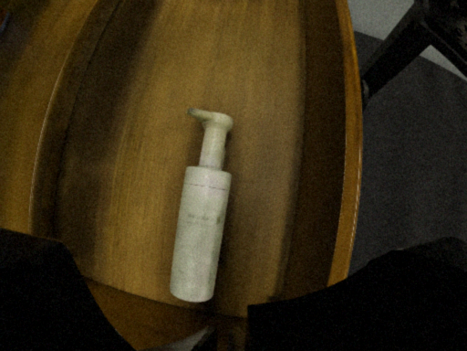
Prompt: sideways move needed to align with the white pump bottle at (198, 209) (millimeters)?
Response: Left 25mm

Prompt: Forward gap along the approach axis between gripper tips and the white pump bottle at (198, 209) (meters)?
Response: 0.105m

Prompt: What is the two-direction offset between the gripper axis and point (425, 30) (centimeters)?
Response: Right 17.7cm, up 19.5cm

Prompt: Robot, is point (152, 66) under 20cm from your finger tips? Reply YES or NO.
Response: NO

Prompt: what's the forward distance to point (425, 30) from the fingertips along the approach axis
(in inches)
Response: 2.5in

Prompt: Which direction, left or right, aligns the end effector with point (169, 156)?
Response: Left

